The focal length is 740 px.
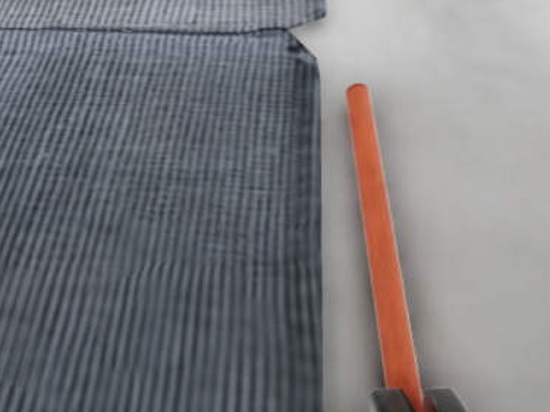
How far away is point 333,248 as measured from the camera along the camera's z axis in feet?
0.70

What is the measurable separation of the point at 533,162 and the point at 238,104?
0.320 ft

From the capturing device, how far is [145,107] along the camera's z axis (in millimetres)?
251

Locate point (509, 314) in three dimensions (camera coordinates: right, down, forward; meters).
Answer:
(0.062, 0.029, 0.197)

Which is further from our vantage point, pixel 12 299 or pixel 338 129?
pixel 338 129

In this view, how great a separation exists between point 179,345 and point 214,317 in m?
0.01

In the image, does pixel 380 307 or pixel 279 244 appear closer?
pixel 380 307

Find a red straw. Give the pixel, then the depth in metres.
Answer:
(380, 241), 0.202 metres

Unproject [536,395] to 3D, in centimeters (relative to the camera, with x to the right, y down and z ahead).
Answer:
(6.4, 4.6, 18.1)

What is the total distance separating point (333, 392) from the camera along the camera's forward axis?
18.1 cm

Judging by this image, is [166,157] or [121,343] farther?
[166,157]

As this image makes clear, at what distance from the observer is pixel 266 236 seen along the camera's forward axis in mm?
212

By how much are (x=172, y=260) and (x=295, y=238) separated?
0.117 feet

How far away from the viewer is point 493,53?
0.27 m

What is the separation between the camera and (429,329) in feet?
0.64

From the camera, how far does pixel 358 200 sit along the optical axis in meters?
0.23

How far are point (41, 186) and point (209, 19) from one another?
101mm

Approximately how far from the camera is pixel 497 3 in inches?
11.66
